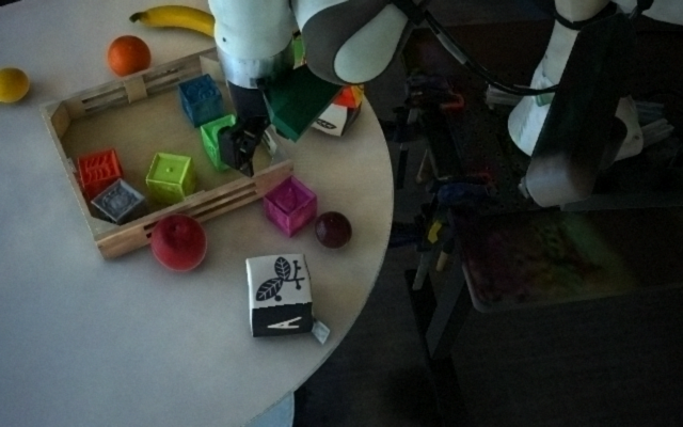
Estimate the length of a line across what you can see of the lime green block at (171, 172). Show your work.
Real size ≈ 7.4 cm
Endpoints: (167, 203), (175, 154)
Size in the image = sqrt((175 - 167)^2 + (203 - 154)^2) = 50 px
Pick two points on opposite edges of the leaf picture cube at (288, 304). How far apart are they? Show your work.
Real size ≈ 10.8 cm
Endpoints: (285, 254), (290, 335)
Size in the image = sqrt((290 - 285)^2 + (335 - 254)^2) = 81 px
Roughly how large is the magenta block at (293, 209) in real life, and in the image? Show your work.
Real size ≈ 7.5 cm
Endpoints: (275, 186), (306, 225)
Size in the image = sqrt((306 - 275)^2 + (225 - 186)^2) = 50 px
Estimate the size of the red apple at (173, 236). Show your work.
Real size ≈ 7.7 cm
Endpoints: (159, 222), (199, 262)
Size in the image = sqrt((199 - 159)^2 + (262 - 222)^2) = 57 px
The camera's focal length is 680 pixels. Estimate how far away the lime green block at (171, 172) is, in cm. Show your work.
Depth = focal length * real size / size in the image = 680 * 7.4 / 50 = 100.6 cm
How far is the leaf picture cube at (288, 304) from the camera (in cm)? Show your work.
Depth = focal length * real size / size in the image = 680 * 10.8 / 81 = 90.7 cm
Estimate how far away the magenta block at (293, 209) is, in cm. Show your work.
Depth = focal length * real size / size in the image = 680 * 7.5 / 50 = 102.0 cm
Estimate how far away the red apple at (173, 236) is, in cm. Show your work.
Depth = focal length * real size / size in the image = 680 * 7.7 / 57 = 91.9 cm
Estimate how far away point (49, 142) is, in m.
1.081
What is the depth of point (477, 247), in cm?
105.5
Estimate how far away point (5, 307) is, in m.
0.918
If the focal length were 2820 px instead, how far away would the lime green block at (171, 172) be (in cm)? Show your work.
Depth = focal length * real size / size in the image = 2820 * 7.4 / 50 = 417.4 cm
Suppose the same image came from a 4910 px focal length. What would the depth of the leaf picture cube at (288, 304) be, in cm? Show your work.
Depth = focal length * real size / size in the image = 4910 * 10.8 / 81 = 654.7 cm
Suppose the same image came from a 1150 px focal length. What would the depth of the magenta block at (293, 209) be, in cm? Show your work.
Depth = focal length * real size / size in the image = 1150 * 7.5 / 50 = 172.5 cm
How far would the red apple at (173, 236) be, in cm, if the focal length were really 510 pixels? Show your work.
Depth = focal length * real size / size in the image = 510 * 7.7 / 57 = 68.9 cm
